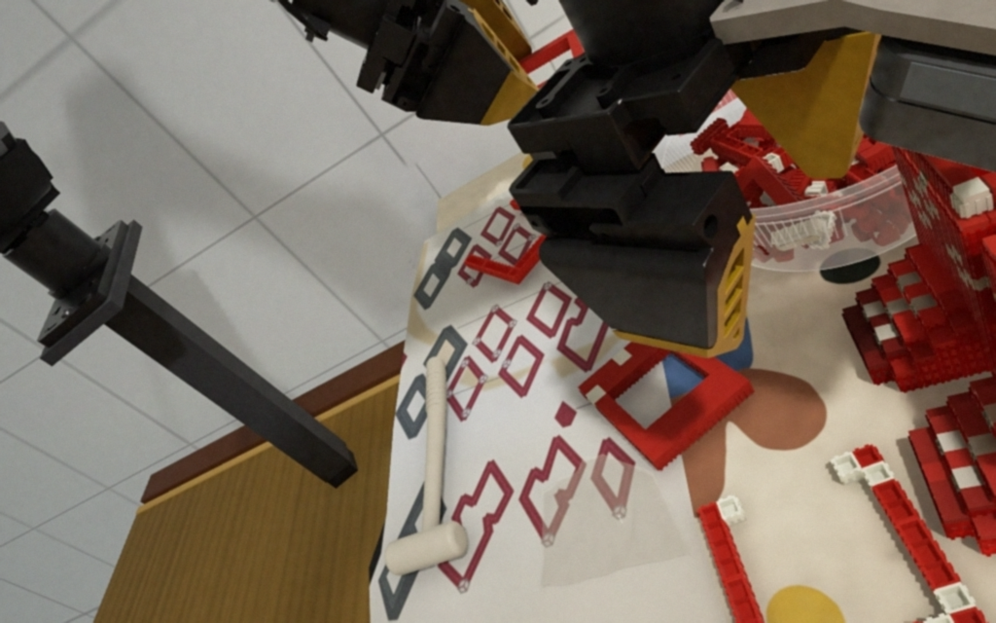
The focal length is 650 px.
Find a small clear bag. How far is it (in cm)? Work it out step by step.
Location: (603, 494)
Opposite edges: (587, 456), (615, 569)
Size in pixels = √((615 - 587)² + (569 - 456)²) = 116 px
Actual size ≈ 5.7 cm
Depth = focal length × actual size / size in pixels = 650 × 5.7 / 116 = 31.9 cm
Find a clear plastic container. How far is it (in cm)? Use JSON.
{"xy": [874, 201], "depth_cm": 28.1}
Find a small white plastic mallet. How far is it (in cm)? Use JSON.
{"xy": [419, 550], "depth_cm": 32.7}
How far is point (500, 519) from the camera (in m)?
0.335
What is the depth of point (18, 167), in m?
0.562
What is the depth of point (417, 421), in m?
0.423
